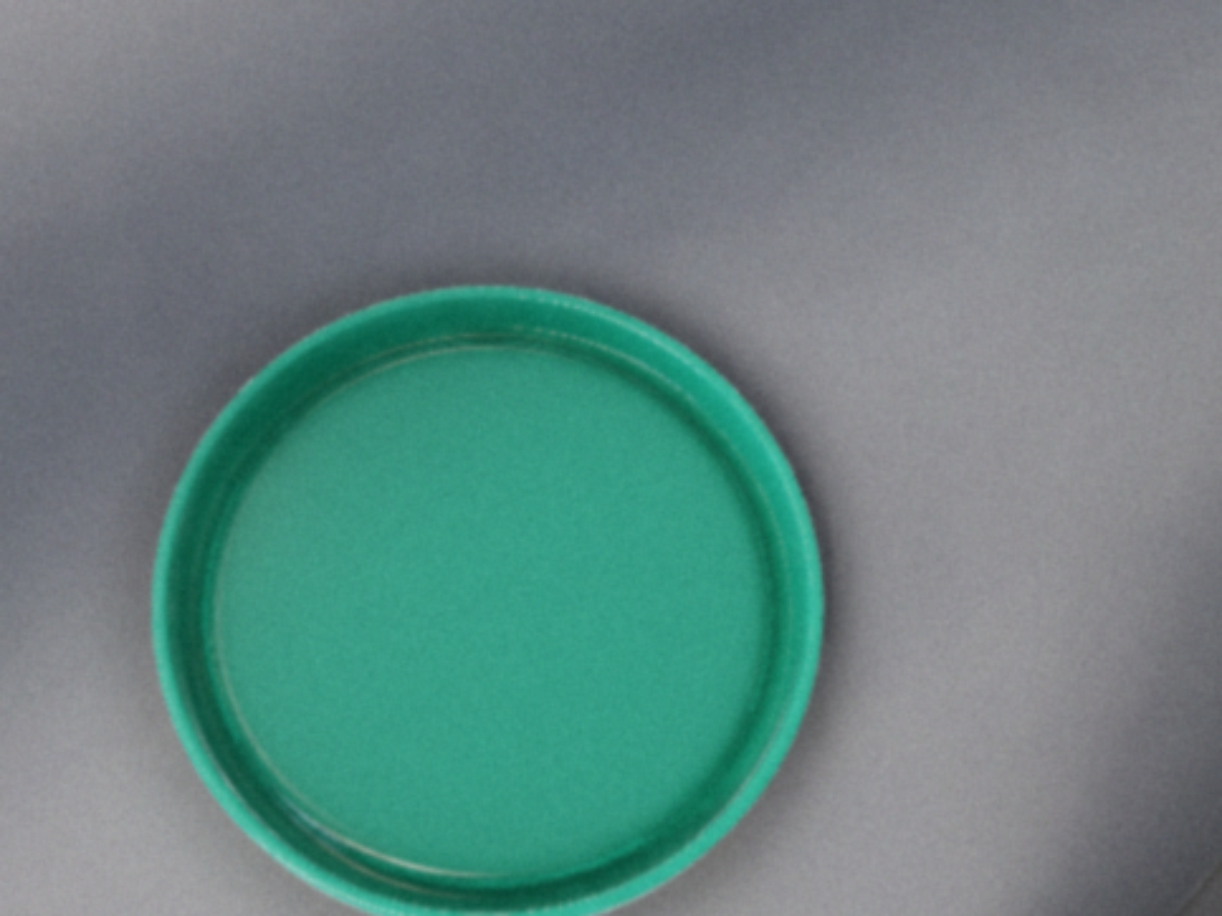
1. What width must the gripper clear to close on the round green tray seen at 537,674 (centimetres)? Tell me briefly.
Maybe 9.2 centimetres.
